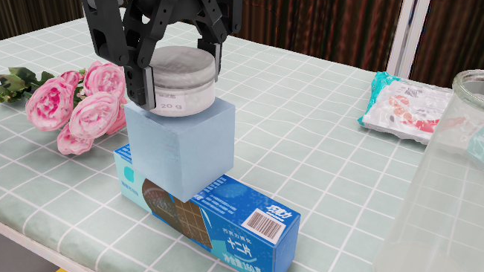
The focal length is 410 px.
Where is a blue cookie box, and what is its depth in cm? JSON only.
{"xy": [241, 221], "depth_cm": 35.5}
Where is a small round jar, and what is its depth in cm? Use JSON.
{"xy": [195, 99], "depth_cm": 33.6}
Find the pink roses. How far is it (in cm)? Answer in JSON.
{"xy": [58, 106], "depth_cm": 46.6}
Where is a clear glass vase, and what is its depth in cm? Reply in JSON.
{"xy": [445, 256], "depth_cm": 31.9}
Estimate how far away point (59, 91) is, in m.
0.471
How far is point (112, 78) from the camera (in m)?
0.498
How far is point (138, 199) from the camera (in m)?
0.439
